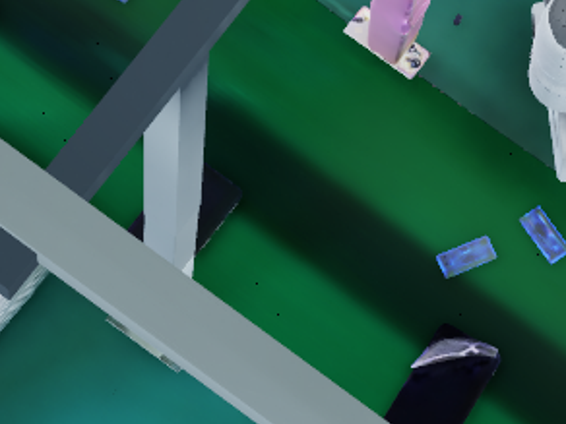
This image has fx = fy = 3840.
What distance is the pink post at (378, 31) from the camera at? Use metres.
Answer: 4.38 m
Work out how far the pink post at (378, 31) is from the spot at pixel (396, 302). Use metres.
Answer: 0.31 m
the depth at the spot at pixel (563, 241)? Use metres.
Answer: 4.41 m
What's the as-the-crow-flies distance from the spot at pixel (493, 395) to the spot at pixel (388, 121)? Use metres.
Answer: 0.35 m
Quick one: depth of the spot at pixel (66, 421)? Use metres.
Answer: 4.32 m
